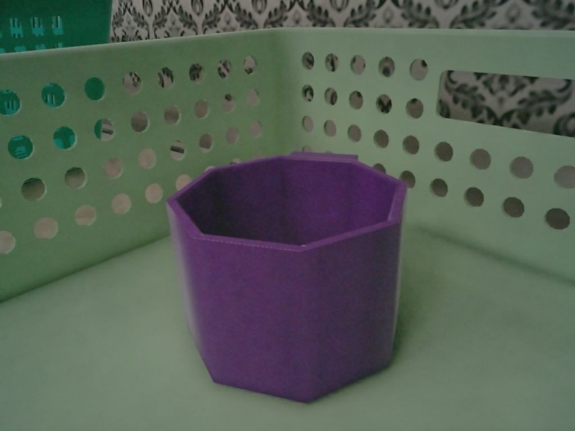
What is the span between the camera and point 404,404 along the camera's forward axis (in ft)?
0.374

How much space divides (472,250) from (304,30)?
0.409 feet

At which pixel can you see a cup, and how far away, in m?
[319,256], 0.099 m

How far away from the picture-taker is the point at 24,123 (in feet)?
0.505

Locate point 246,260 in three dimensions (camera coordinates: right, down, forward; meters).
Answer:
(-0.009, 0.010, 0.101)

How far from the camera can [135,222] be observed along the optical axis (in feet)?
0.621

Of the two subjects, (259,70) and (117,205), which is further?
(117,205)

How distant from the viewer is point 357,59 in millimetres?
250

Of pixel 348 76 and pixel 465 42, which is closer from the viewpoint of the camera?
pixel 465 42

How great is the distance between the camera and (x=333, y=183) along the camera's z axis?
0.152 metres

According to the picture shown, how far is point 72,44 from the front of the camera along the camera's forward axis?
25.9 cm

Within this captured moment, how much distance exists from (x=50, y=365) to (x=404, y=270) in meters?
0.120

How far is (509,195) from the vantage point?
0.543 feet

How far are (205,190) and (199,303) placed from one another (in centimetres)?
3.9

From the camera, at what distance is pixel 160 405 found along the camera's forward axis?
0.117m

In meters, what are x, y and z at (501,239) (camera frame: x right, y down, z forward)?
(0.080, 0.009, 0.172)

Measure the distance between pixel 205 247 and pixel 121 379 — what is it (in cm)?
5.1

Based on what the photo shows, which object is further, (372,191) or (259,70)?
(259,70)
